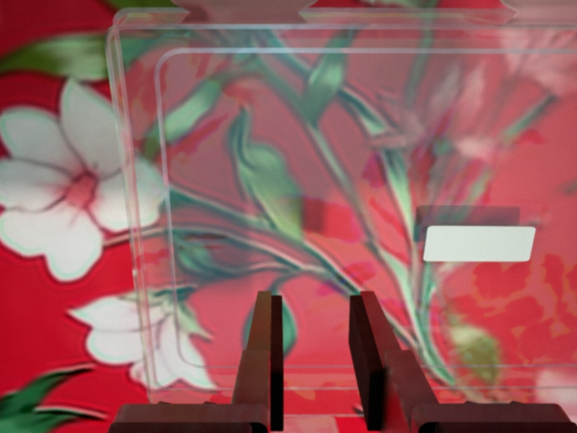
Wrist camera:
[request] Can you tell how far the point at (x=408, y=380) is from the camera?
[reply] 14.9 cm
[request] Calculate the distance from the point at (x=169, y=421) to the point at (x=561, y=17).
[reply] 14.2 cm
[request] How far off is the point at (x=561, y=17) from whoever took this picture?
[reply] 19.3 cm
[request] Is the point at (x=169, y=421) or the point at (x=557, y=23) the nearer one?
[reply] the point at (x=169, y=421)
